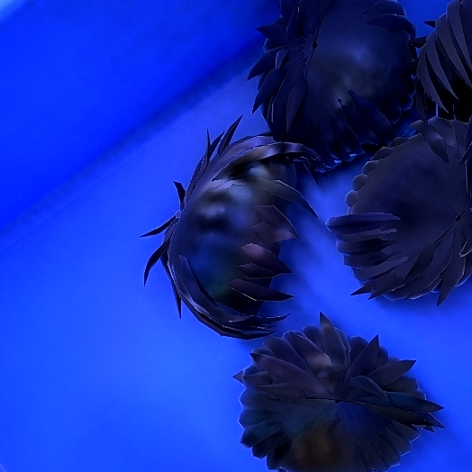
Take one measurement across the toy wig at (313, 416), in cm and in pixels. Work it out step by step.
True size ≈ 4.7 cm
Edge pixels: (265, 456), (388, 355)
Apparent size = √((388 - 265)² + (456 - 355)²) = 159 px
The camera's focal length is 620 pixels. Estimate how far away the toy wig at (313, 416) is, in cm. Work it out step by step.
Depth = focal length · true size / apparent size = 620 · 4.7 / 159 = 18.3 cm
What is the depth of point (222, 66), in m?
0.21
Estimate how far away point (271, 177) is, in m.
0.18
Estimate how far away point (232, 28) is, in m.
0.19
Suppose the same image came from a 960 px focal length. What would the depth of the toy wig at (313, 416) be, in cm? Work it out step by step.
Depth = focal length · true size / apparent size = 960 · 4.7 / 159 = 28.4 cm
